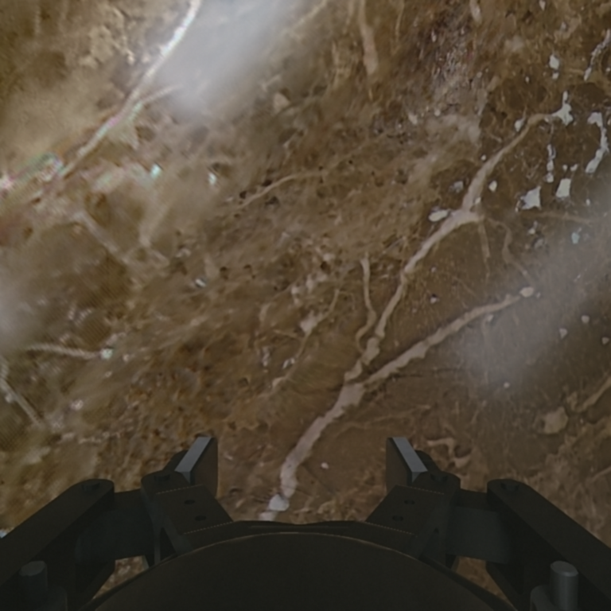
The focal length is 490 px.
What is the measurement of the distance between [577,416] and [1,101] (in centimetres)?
31.5

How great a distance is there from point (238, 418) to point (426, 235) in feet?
0.417

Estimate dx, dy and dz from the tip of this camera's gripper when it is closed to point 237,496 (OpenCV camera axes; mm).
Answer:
(-32, 34, 55)

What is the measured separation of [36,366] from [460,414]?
0.681 ft

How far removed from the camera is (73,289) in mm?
238

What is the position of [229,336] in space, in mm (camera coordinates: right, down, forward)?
(-37, 15, 239)

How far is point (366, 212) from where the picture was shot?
0.235 meters

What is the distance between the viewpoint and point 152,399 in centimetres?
24.0

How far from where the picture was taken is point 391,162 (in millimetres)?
234

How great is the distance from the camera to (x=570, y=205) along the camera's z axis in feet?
0.770

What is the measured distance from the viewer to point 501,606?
0.089 meters

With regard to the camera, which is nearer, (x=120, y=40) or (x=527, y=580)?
(x=527, y=580)

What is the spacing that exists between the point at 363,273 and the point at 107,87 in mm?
150

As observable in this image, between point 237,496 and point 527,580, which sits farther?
point 237,496

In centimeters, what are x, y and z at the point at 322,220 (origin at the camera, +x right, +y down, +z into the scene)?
(0.8, -4.0, 23.6)

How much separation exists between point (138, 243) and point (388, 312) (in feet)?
0.410

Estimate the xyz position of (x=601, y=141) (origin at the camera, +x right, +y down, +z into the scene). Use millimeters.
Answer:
(140, -78, 233)

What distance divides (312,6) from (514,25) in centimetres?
9.5

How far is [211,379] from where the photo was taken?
9.44 inches

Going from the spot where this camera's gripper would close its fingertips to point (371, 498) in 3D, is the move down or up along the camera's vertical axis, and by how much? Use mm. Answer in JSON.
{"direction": "down", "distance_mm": 35}

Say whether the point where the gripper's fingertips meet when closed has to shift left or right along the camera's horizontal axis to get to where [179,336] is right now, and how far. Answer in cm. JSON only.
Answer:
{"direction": "left", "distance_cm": 6.0}

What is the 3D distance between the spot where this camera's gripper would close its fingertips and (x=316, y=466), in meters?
0.058

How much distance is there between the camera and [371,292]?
23.7cm

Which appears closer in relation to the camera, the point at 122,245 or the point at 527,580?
the point at 527,580

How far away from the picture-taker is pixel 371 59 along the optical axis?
232 millimetres
